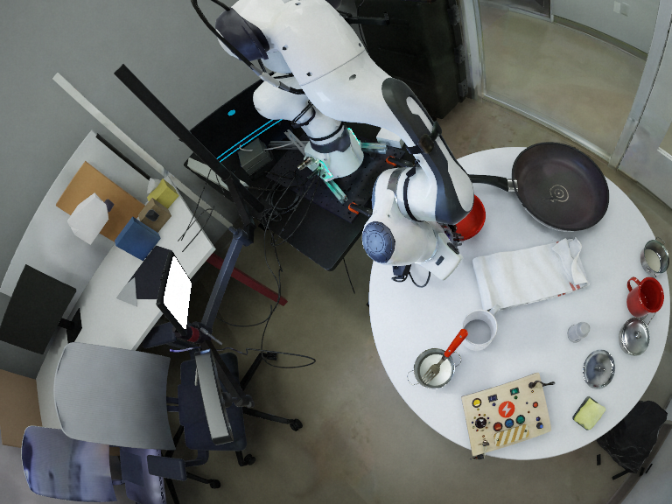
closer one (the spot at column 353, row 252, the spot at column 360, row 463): the spot at column 360, row 463
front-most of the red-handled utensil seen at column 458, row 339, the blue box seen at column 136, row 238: the red-handled utensil
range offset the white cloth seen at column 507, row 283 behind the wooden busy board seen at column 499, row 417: 11.7 cm
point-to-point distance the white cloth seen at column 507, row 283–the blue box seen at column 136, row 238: 145.5 cm
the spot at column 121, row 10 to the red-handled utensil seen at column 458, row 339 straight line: 183.2 cm
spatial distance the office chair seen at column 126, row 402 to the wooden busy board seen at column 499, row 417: 131.8 cm
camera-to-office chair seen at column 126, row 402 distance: 95.6 cm
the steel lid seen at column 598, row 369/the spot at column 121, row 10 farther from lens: the spot at column 121, row 10
